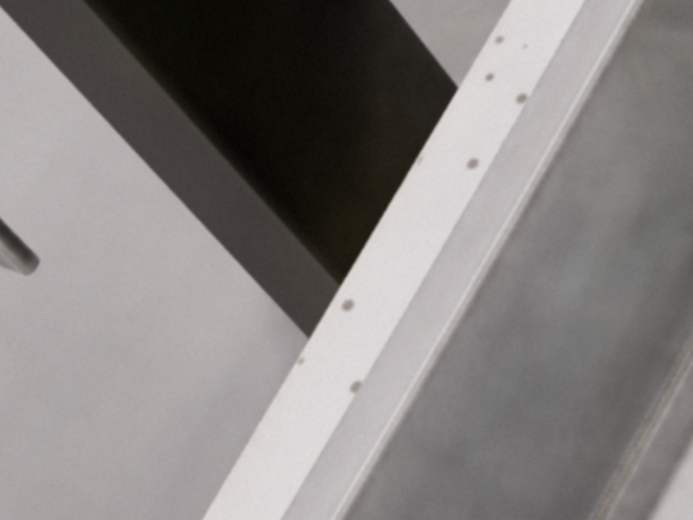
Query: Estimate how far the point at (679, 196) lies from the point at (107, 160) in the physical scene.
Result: 36.3 inches
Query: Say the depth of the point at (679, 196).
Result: 30.2 inches
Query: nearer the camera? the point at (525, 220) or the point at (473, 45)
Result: the point at (525, 220)
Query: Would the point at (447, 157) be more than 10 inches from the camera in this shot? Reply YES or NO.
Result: YES
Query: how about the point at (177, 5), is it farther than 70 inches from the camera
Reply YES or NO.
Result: NO
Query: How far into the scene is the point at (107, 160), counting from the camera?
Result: 65.7 inches
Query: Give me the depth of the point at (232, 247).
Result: 42.6 inches
